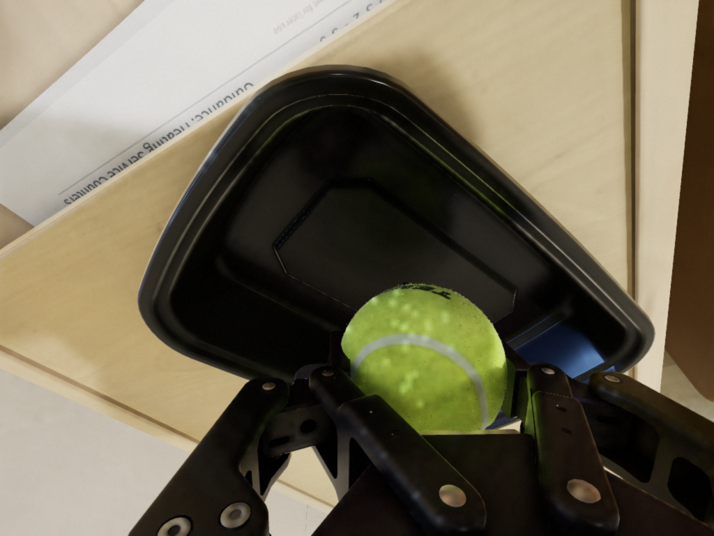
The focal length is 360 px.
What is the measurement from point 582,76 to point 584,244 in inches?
3.41

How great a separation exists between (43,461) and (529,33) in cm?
45.0

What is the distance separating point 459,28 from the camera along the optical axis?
0.392ft

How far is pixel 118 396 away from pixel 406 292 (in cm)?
25.6

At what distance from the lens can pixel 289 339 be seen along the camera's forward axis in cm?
19.9

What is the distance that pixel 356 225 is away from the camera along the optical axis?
16.6 cm

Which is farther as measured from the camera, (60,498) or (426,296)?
(60,498)

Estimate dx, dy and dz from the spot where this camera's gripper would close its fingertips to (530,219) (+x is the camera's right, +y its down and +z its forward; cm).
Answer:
(3.4, -5.2, -4.9)

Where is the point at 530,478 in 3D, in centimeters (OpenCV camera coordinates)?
(3.8, 4.6, 7.7)

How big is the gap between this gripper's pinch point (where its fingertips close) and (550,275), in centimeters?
9.2

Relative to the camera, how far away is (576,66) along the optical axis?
0.420 feet

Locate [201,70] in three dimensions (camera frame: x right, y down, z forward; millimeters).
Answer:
(-65, -83, 150)

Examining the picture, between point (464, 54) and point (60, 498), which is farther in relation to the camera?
point (60, 498)

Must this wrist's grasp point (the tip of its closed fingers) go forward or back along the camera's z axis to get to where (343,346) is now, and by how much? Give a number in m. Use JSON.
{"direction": "back", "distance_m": 0.030}

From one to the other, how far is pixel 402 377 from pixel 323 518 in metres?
0.592

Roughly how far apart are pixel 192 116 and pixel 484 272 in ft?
0.530

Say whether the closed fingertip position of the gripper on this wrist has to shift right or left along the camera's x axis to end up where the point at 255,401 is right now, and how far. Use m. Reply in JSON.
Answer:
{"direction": "left", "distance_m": 0.053}

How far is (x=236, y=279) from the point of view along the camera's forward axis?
19.0 cm

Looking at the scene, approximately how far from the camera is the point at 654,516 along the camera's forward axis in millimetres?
69

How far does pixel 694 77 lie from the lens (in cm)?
25.3

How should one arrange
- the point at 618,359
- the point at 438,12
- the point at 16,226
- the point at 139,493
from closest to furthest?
the point at 438,12 < the point at 618,359 < the point at 16,226 < the point at 139,493

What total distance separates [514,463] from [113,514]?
1.371ft

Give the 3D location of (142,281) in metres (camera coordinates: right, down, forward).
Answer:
(-0.081, 0.005, 0.134)

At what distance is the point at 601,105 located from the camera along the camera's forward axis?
5.41 inches

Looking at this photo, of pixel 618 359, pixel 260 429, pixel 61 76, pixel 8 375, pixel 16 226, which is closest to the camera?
pixel 260 429

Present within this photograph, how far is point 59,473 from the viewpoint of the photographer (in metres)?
0.313

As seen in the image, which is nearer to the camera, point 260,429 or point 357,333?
point 260,429
